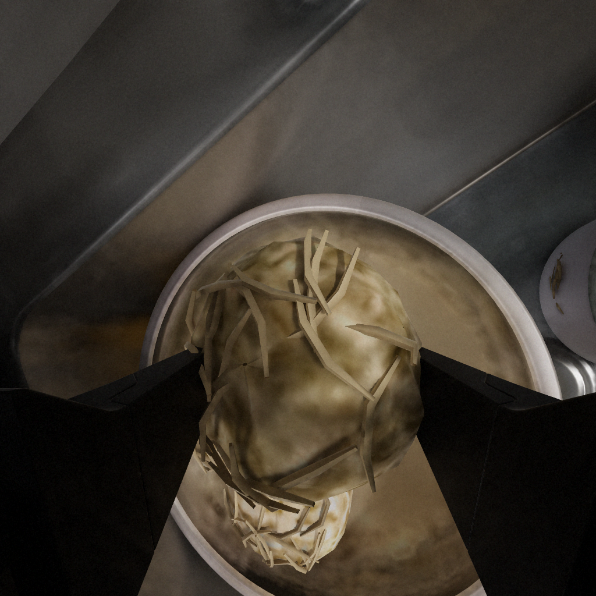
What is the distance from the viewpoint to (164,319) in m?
0.22

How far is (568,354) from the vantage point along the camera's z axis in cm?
34.5

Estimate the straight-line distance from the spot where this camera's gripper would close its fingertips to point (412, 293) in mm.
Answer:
131

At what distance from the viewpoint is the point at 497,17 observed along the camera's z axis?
0.17 metres

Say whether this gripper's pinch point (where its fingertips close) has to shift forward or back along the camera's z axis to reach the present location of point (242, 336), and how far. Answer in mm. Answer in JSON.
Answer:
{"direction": "back", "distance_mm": 24}

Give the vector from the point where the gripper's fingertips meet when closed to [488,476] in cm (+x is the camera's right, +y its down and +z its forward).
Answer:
(3.5, 1.5, -4.9)

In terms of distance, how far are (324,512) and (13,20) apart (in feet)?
0.93

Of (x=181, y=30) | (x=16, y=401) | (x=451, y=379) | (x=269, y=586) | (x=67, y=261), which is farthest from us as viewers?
(x=269, y=586)

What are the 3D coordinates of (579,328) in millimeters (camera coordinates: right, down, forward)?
(230, 25, 273)

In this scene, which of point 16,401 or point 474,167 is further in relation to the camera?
point 474,167

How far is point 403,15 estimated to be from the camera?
0.14 meters

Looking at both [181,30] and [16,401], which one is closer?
[16,401]

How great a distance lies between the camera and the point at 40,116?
0.18 m

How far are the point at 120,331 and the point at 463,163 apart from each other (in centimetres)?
34.2

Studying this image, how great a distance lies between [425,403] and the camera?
9.0 centimetres

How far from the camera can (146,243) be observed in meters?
0.19

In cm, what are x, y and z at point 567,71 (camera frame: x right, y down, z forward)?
(20.9, -17.6, 25.9)

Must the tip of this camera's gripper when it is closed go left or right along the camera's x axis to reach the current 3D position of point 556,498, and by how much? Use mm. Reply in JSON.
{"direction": "right", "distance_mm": 37}

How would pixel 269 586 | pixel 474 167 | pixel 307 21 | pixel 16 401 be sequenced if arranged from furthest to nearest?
pixel 474 167, pixel 269 586, pixel 307 21, pixel 16 401

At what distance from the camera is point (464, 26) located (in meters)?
0.16

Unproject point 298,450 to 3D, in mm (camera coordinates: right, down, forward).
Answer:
(0, 38, 82)

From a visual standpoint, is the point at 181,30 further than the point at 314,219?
No

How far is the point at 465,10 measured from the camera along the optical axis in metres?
0.15

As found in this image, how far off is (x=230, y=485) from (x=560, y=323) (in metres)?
0.34

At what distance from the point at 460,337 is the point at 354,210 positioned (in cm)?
10.6

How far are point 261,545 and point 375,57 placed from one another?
0.869 feet

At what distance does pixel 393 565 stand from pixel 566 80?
384mm
